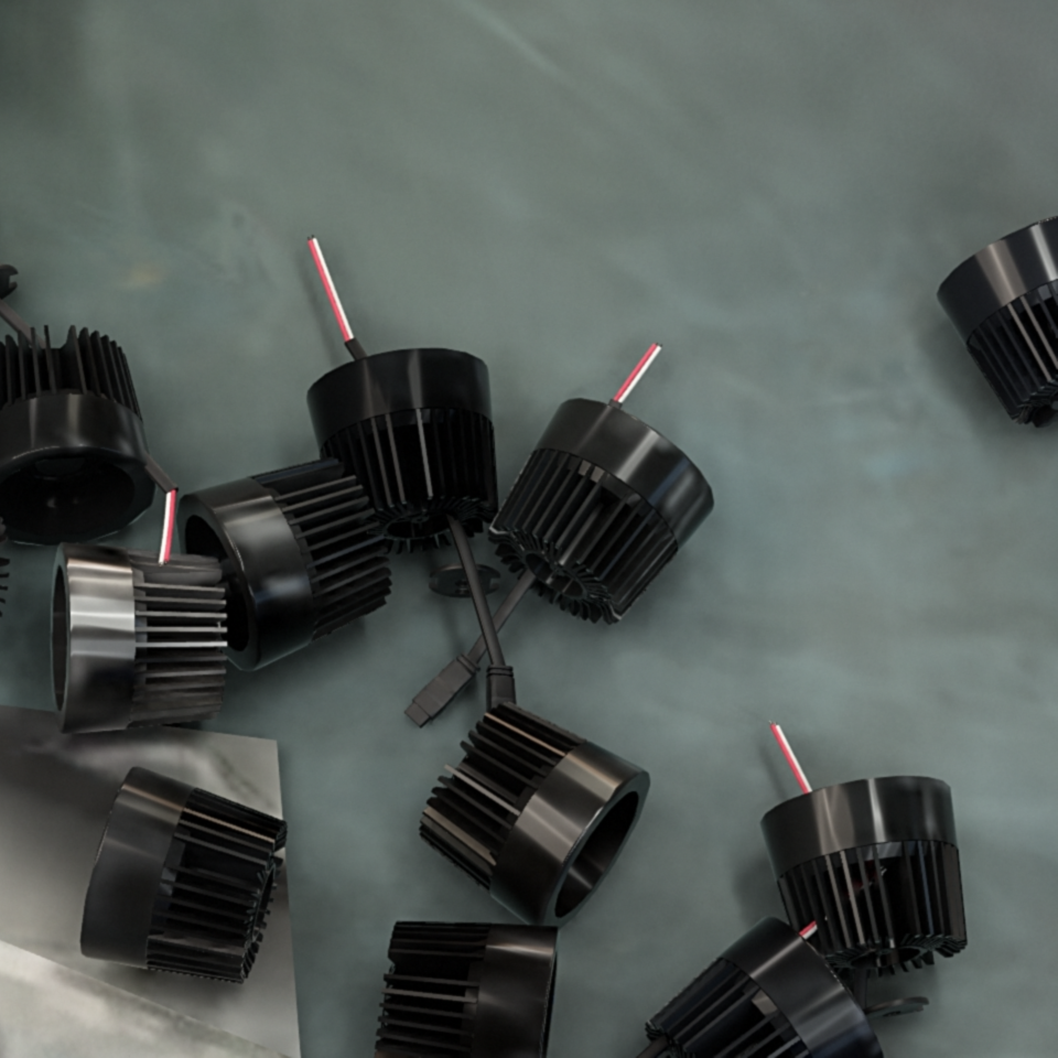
Please work out how wide the lamp housing @ (582, 511) is.
0.06 m.
